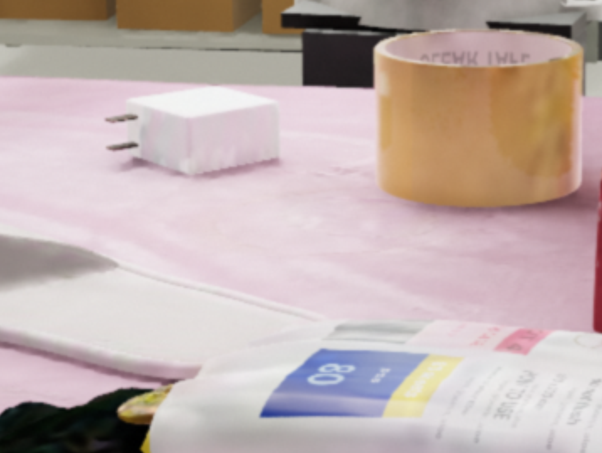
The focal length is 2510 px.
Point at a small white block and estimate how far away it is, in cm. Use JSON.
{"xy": [179, 130], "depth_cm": 108.6}
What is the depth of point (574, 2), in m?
1.46
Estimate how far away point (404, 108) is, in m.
1.04
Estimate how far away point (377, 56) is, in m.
1.05
